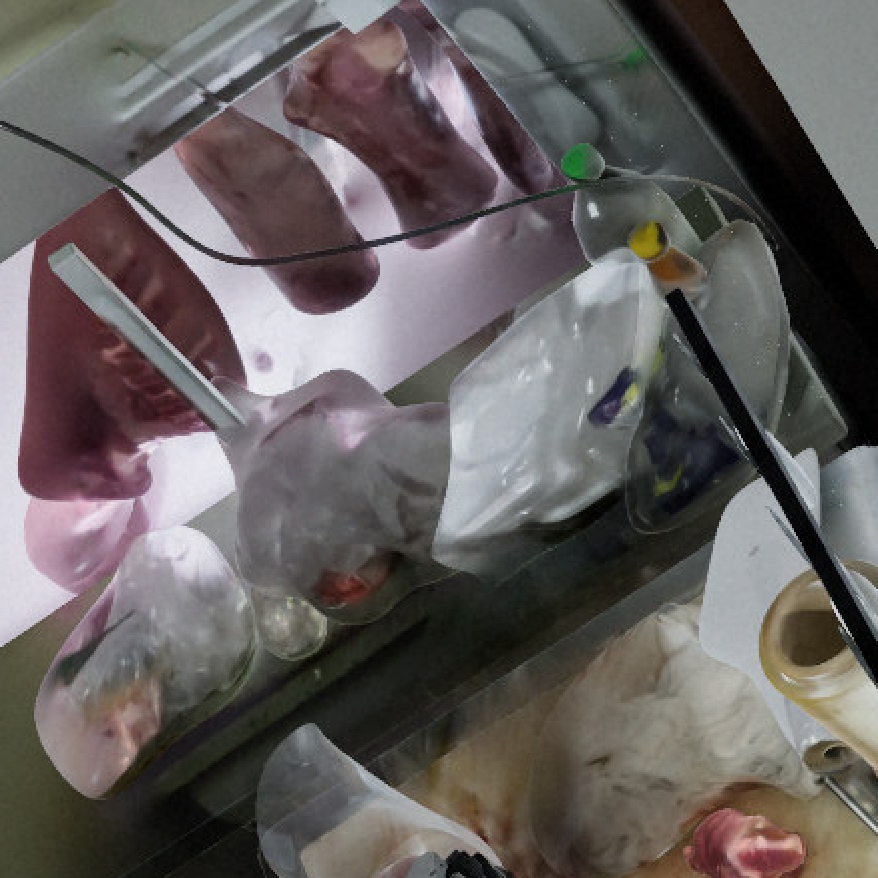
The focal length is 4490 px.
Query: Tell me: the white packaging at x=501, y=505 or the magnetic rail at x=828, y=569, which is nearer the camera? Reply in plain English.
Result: The magnetic rail, by the look of it.
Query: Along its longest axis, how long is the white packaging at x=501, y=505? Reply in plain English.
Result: Estimated 28 centimeters.
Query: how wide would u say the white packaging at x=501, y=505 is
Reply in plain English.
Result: Roughly 18 centimeters.
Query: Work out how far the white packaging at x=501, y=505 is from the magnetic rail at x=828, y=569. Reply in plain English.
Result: Somewhere around 125 centimeters.
